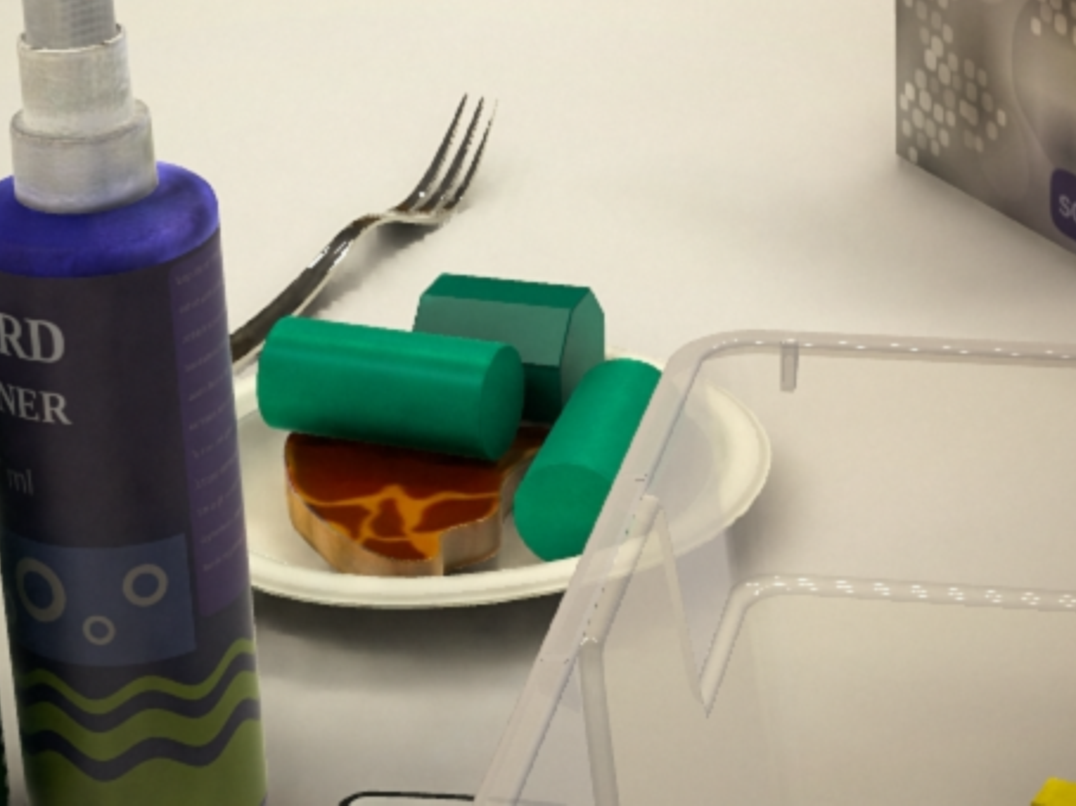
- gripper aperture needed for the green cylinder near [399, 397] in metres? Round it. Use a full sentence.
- Side to side, the width of the green cylinder near [399, 397] is about 0.03 metres.
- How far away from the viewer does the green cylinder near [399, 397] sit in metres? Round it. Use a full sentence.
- The camera's distance to the green cylinder near [399, 397] comes out to 0.87 metres.
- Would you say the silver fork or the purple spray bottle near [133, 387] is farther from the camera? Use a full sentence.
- Of the silver fork and the purple spray bottle near [133, 387], the more distant from the viewpoint is the silver fork.
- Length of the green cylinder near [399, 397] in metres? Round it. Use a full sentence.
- The true length of the green cylinder near [399, 397], not its pixel size, is 0.07 metres.
